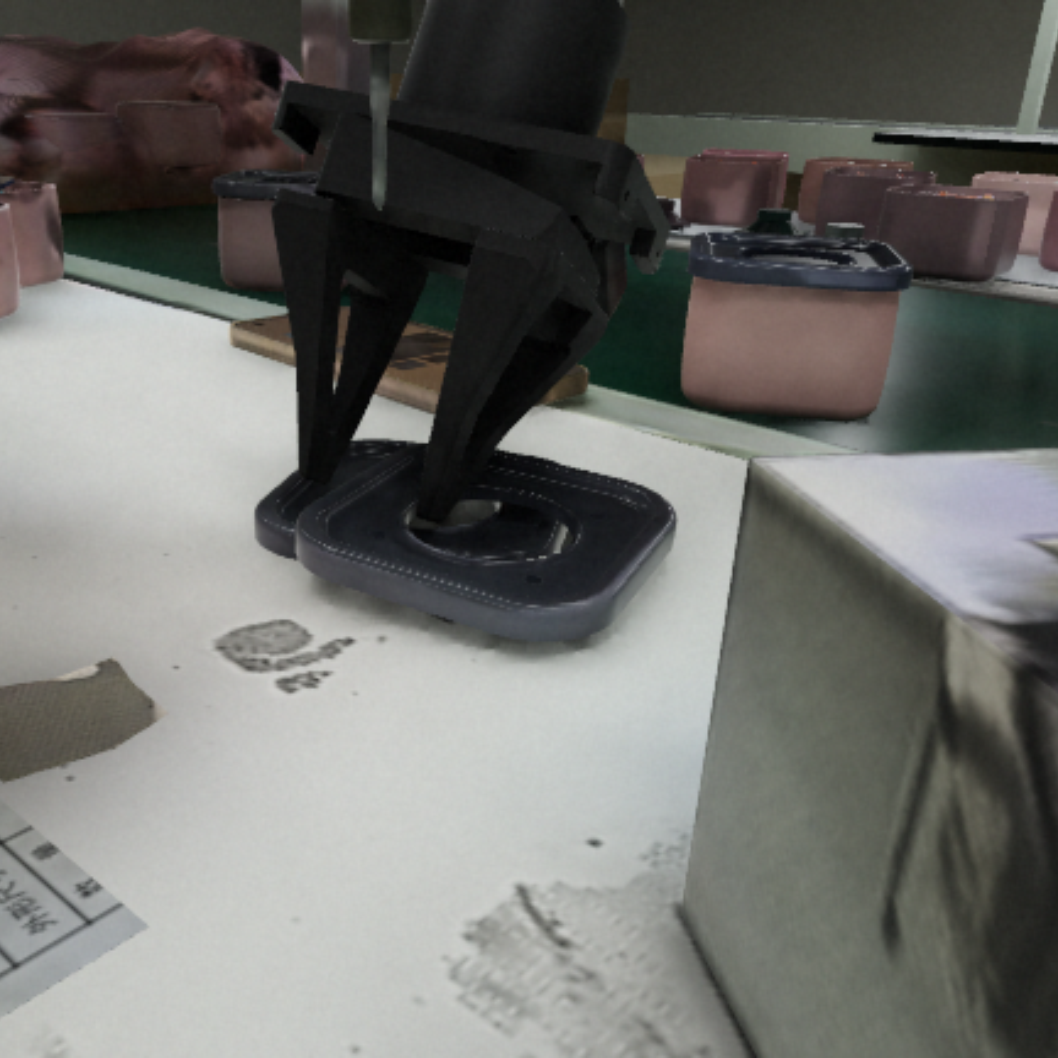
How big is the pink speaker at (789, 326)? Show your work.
Physical size ≈ 8.3 cm
Edges: (686, 319), (893, 333)
Size in pixels = sqrt((893 - 686)^2 + (333 - 319)^2) = 207 px
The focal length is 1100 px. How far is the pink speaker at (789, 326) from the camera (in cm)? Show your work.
Depth = focal length * physical size / size in pixels = 1100 * 8.3 / 207 = 44.1 cm
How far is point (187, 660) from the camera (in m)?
0.253
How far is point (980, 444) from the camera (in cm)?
44.0
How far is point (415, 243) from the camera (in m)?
0.331
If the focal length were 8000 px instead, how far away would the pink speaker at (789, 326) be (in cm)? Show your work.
Depth = focal length * physical size / size in pixels = 8000 * 8.3 / 207 = 320.8 cm
